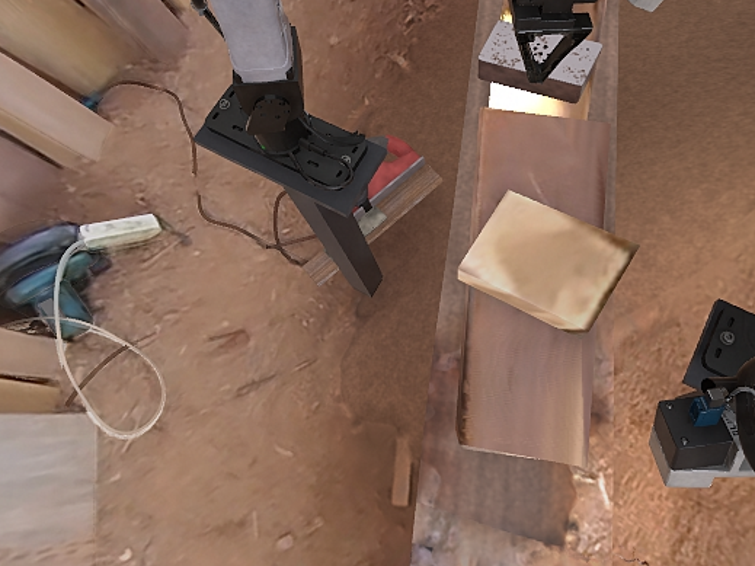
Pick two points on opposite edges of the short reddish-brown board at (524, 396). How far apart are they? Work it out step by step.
Real span: about 13.2 cm
Endpoints: (520, 455), (530, 314)
Span in pixels = sqrt((530 - 520)^2 + (455 - 314)^2) = 141 px
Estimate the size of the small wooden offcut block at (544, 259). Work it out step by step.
Real span: about 13.4 cm
Endpoints: (483, 230), (612, 293)
Span in pixels = sqrt((612 - 483)^2 + (293 - 230)^2) = 144 px
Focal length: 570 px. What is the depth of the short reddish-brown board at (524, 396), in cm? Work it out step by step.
Distance = focal length * real span / span in pixels = 570 * 13.2 / 141 = 53.4 cm
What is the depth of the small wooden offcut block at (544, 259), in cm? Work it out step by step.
Distance = focal length * real span / span in pixels = 570 * 13.4 / 144 = 53.0 cm
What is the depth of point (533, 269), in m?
0.542
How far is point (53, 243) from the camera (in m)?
1.234
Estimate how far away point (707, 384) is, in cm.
30.8
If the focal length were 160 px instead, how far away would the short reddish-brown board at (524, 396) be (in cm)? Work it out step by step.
Distance = focal length * real span / span in pixels = 160 * 13.2 / 141 = 15.0 cm
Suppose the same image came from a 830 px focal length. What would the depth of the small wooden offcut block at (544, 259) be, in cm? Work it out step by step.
Distance = focal length * real span / span in pixels = 830 * 13.4 / 144 = 77.2 cm
